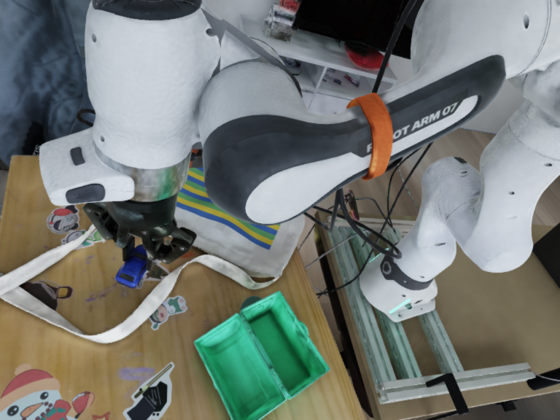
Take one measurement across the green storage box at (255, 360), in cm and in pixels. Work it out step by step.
Real size ≈ 15.6 cm
Edges: (215, 387), (306, 327)
Size in the image = sqrt((306 - 215)^2 + (387 - 327)^2) = 109 px
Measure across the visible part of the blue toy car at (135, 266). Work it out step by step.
Real size ≈ 3.2 cm
Edges: (125, 261), (146, 272)
Size in the image = sqrt((146 - 125)^2 + (272 - 261)^2) = 24 px
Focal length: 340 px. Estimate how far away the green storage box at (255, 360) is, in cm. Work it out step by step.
Distance from the camera = focal length * real size / size in the image = 340 * 15.6 / 109 = 48.7 cm
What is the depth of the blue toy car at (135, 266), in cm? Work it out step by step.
Distance from the camera = focal length * real size / size in the image = 340 * 3.2 / 24 = 45.3 cm
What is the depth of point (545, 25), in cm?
28.8
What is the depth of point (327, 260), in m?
1.033
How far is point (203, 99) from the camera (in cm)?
28.1
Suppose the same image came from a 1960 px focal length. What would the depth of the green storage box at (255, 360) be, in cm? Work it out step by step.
Distance from the camera = focal length * real size / size in the image = 1960 * 15.6 / 109 = 280.5 cm
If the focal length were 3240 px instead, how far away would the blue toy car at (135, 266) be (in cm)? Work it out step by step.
Distance from the camera = focal length * real size / size in the image = 3240 * 3.2 / 24 = 432.0 cm
